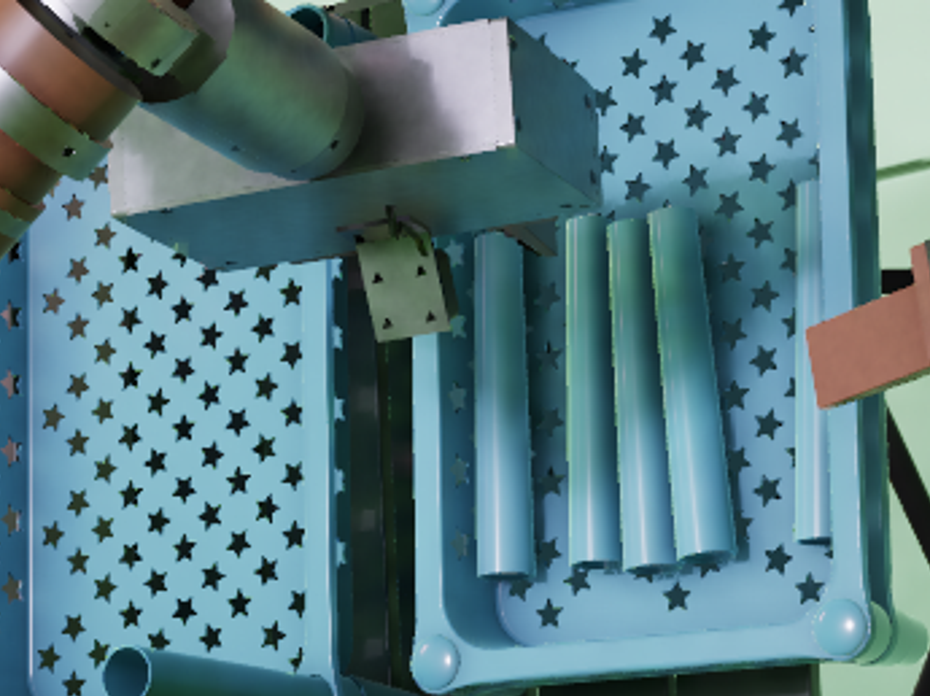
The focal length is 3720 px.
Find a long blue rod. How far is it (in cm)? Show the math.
Location: (688, 290)
Opposite edges: (672, 207), (708, 563)
Size in pixels = √((708 − 672)² + (563 − 207)²) = 358 px
Physical size ≈ 13.1 cm
Depth = focal length × physical size ÷ size in pixels = 3720 × 13.1 ÷ 358 = 136.1 cm
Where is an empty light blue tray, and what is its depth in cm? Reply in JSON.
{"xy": [39, 484], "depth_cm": 150.6}
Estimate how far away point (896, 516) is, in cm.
188.5
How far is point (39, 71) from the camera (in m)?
1.055
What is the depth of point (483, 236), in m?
1.410
